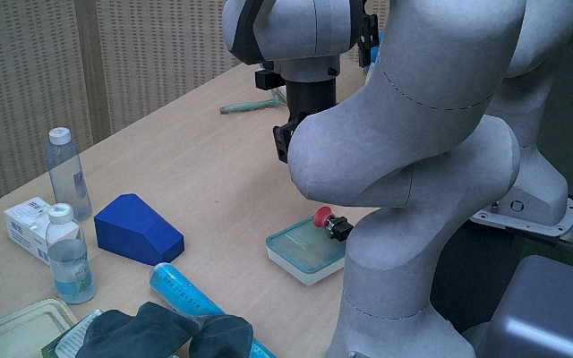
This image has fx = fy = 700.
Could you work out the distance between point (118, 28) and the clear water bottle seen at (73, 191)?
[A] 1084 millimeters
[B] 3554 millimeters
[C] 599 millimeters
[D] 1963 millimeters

[A]

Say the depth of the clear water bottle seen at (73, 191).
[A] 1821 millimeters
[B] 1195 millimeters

[B]

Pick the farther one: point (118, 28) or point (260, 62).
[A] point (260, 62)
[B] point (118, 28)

[B]

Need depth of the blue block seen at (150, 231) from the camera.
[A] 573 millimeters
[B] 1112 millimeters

[B]

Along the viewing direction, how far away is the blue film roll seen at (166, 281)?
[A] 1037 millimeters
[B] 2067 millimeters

[A]

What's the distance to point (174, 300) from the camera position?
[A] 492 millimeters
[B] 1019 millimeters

[B]

